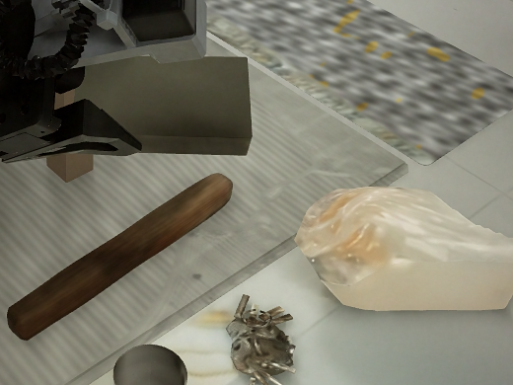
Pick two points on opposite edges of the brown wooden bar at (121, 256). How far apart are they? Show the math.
Actual size ≈ 3.8 cm
Opposite edges: (110, 239), (131, 270)
Size in pixels = √((131 − 110)² + (270 − 239)²) = 37 px
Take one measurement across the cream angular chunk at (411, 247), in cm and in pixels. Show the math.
Actual size ≈ 12.8 cm
Opposite edges: (411, 188), (411, 309)
Size in pixels = 309 − 188 = 121 px
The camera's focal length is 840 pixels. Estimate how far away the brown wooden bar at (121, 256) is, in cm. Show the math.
Distance from the camera = focal length × actual size / size in pixels = 840 × 3.8 / 37 = 86.3 cm
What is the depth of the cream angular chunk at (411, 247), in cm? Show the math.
Distance from the camera = focal length × actual size / size in pixels = 840 × 12.8 / 121 = 88.9 cm
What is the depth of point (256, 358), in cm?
78.6
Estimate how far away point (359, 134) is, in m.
1.06
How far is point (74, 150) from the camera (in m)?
0.49
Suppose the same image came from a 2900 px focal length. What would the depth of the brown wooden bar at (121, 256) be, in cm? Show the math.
Distance from the camera = focal length × actual size / size in pixels = 2900 × 3.8 / 37 = 297.8 cm
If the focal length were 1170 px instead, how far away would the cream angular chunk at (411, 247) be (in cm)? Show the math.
Distance from the camera = focal length × actual size / size in pixels = 1170 × 12.8 / 121 = 123.8 cm
